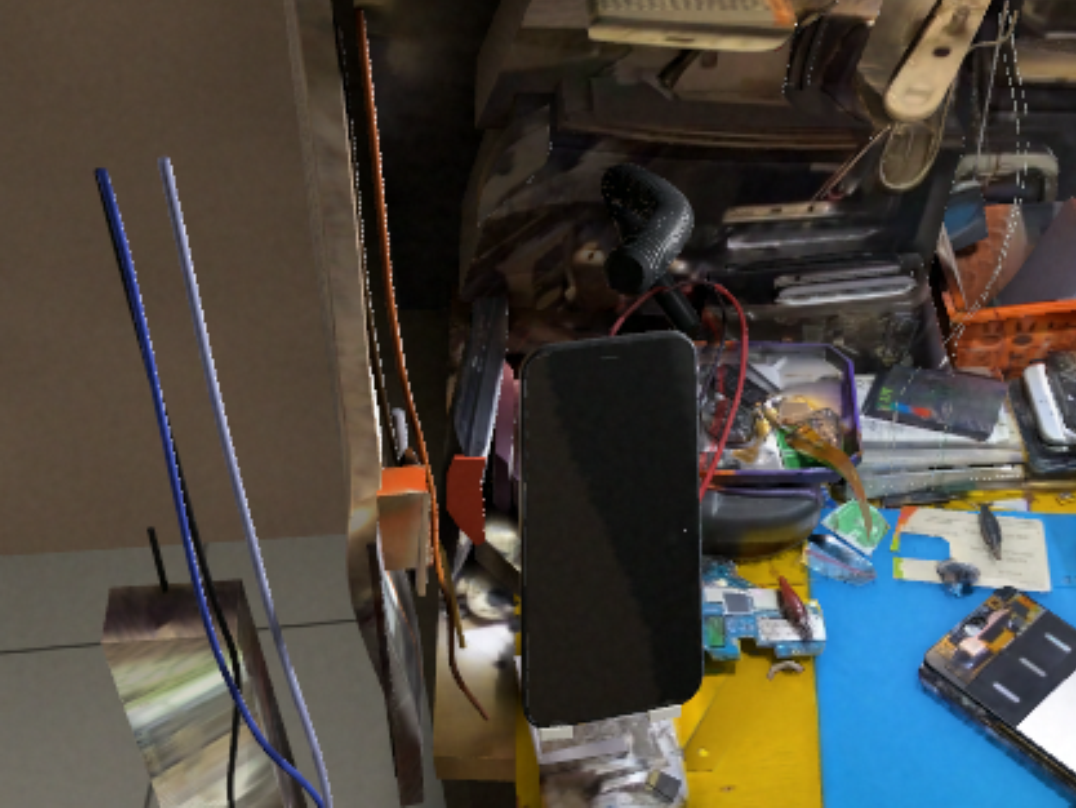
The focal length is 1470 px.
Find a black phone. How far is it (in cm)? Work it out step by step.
Location: (602, 610)
Edge pixels: (607, 338), (613, 717)
Apparent size = √((613 − 607)² + (717 − 338)²) = 379 px
True size ≈ 17.5 cm
Distance from the camera = focal length × true size ÷ apparent size = 1470 × 17.5 ÷ 379 = 67.9 cm
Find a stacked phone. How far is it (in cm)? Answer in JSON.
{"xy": [1043, 401], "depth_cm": 85.8}
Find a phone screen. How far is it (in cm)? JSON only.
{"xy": [1005, 659], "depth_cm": 74.7}
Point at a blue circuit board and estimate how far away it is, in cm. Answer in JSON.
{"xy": [721, 633], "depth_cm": 76.3}
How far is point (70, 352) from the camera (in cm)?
152.4
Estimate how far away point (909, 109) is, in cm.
78.2
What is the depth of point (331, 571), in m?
1.688
